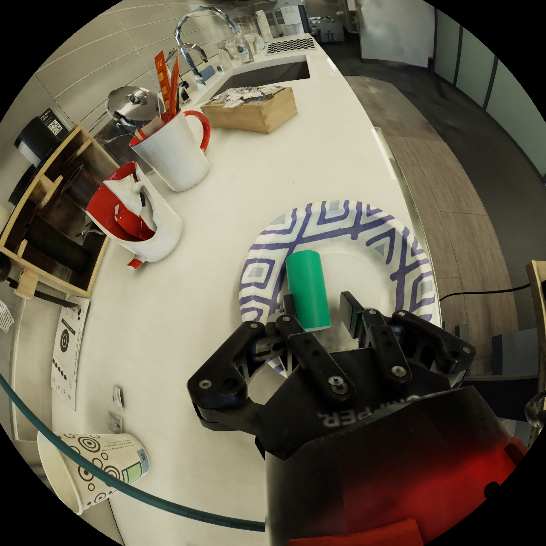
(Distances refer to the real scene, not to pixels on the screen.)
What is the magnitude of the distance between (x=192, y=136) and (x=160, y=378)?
317mm

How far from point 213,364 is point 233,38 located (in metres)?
1.30

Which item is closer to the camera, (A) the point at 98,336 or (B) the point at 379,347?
(B) the point at 379,347

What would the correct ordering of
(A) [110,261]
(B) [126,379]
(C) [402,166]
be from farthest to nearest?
1. (C) [402,166]
2. (A) [110,261]
3. (B) [126,379]

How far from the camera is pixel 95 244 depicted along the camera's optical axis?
31.3 centimetres

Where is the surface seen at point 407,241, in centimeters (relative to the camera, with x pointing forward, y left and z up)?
(14.7, -10.7, 2.5)

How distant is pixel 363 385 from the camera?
6.8 cm

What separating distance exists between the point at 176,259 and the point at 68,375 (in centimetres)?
30.6

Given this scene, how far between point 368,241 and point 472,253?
53.16 inches

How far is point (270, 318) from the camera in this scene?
0.433 ft

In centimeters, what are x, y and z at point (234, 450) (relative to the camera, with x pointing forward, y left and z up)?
(14.6, 3.5, -16.2)

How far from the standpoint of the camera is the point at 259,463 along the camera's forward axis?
137 mm

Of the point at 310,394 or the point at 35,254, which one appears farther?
the point at 35,254

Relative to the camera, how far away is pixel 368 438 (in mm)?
30

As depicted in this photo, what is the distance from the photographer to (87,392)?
0.20 metres

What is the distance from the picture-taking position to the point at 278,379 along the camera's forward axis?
0.17 metres

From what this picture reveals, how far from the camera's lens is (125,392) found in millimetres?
192
